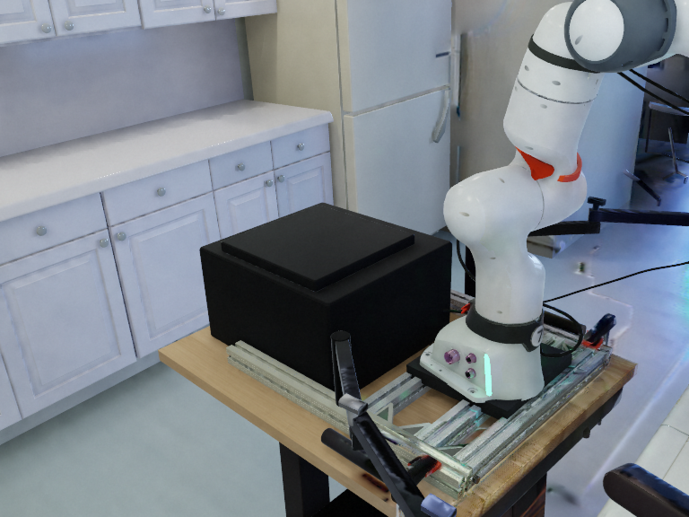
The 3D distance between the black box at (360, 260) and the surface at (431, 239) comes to 0.7 ft.
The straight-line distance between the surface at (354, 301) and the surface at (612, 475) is 2.1 ft.
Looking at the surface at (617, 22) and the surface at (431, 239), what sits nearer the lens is the surface at (617, 22).
